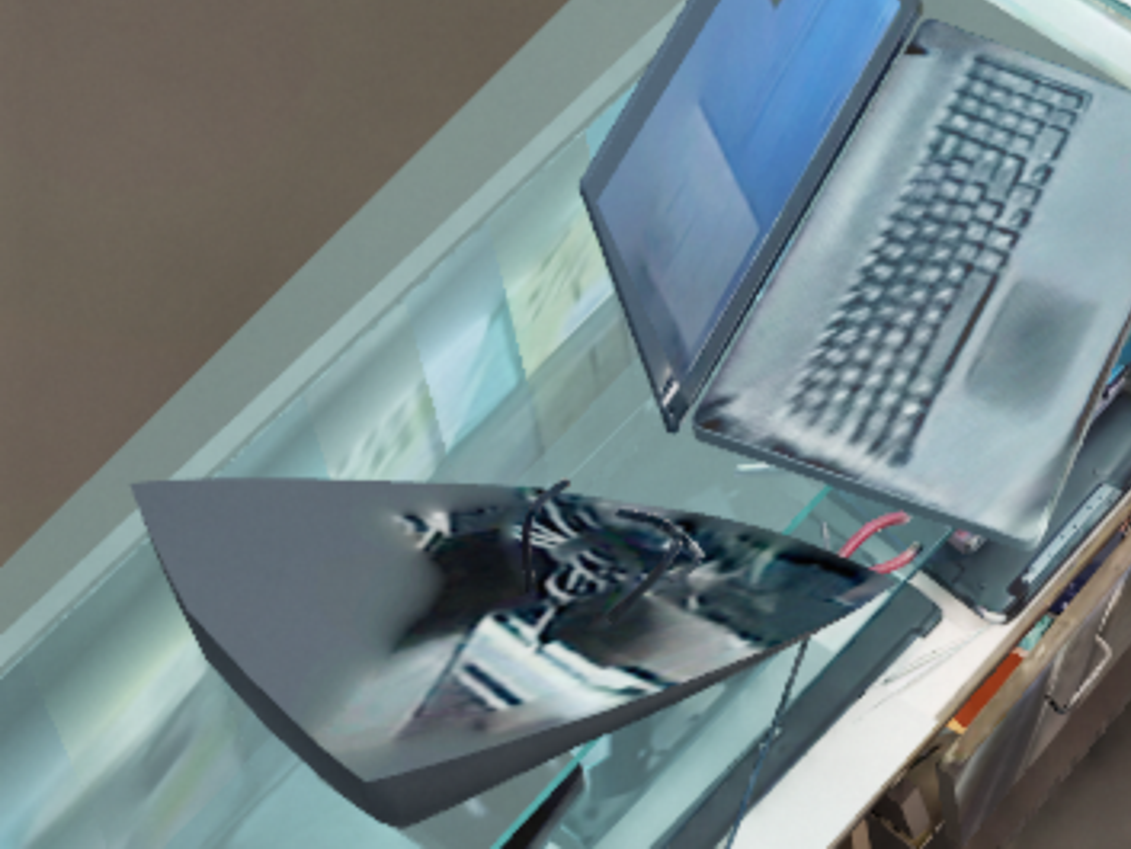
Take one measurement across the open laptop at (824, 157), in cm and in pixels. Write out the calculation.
Physical size: about 41.3 cm
Edge pixels: (654, 56), (1127, 338)
Apparent size = sqrt((1127 - 654)^2 + (338 - 56)^2) = 551 px
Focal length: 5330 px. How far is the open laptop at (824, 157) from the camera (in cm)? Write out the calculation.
Depth = focal length * physical size / apparent size = 5330 * 41.3 / 551 = 399.5 cm
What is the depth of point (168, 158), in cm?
527.9
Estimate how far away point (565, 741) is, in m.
3.656
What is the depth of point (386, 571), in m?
3.715
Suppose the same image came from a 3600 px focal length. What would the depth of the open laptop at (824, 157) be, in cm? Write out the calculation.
Depth = focal length * physical size / apparent size = 3600 * 41.3 / 551 = 269.8 cm
